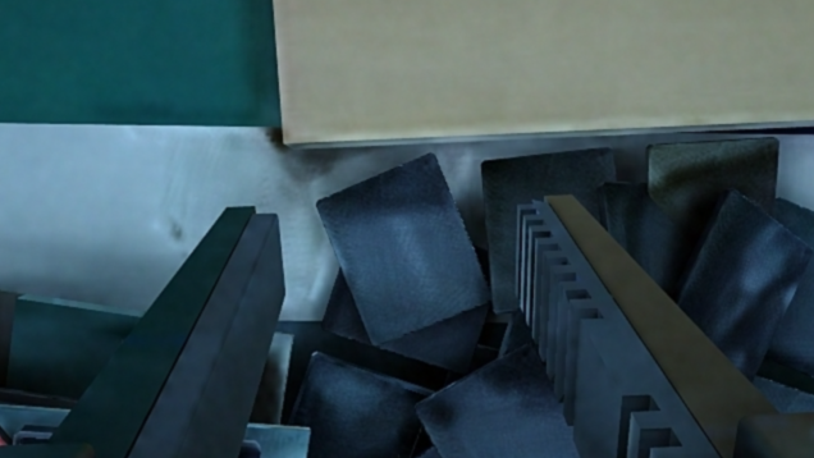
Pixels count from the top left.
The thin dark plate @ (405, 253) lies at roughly 147 millimetres from the camera.
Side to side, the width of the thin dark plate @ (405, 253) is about 26 millimetres.
